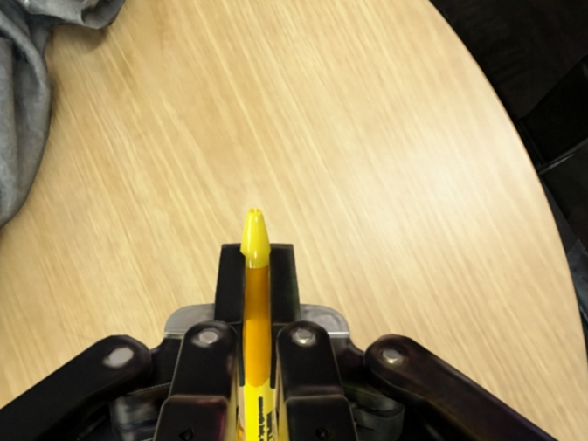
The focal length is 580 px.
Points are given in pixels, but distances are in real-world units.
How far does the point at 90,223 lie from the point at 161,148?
73mm

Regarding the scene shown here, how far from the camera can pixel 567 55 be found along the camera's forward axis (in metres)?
1.140

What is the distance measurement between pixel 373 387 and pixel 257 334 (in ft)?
0.182

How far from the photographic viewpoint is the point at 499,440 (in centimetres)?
10.6

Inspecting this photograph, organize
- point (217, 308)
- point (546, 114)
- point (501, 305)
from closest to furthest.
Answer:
point (217, 308), point (501, 305), point (546, 114)

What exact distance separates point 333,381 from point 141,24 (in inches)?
14.57

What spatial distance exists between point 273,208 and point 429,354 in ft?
0.906

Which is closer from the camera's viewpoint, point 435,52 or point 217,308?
point 217,308

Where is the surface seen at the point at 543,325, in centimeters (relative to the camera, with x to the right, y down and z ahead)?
(15.5, 6.5, 37.2)

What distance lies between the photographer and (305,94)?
402 millimetres

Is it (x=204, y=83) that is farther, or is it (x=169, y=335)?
(x=204, y=83)

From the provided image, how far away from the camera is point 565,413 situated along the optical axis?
14.36 inches

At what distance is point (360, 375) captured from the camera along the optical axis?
126 mm

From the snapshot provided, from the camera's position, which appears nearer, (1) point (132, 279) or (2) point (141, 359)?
(2) point (141, 359)

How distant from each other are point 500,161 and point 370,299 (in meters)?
0.123

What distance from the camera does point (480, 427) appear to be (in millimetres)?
108

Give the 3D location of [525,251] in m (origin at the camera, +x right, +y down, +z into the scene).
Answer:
(0.146, 0.020, 0.378)

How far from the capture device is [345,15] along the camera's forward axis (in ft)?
1.333

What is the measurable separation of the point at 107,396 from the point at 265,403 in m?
0.082

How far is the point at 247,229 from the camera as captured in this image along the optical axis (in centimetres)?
15.7

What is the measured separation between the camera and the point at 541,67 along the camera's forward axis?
3.746 feet

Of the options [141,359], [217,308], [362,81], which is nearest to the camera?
[141,359]

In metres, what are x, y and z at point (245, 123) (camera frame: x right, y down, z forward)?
(-0.034, -0.068, 0.403)
